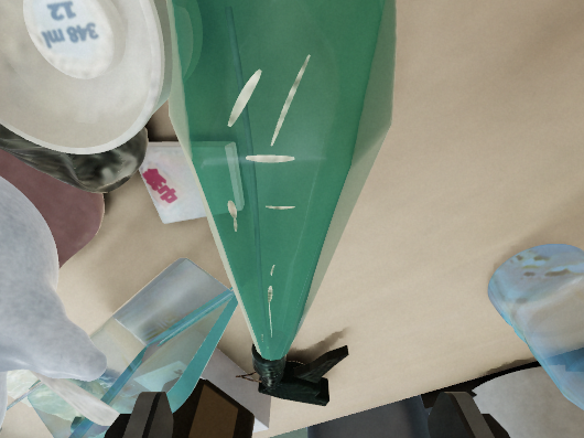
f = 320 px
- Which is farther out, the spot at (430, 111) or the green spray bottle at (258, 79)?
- the spot at (430, 111)
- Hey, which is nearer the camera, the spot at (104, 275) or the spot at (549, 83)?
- the spot at (549, 83)
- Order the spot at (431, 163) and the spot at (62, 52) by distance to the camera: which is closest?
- the spot at (62, 52)
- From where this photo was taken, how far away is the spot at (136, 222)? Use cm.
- approximately 22.3 cm
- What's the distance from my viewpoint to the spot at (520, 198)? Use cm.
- approximately 20.8 cm
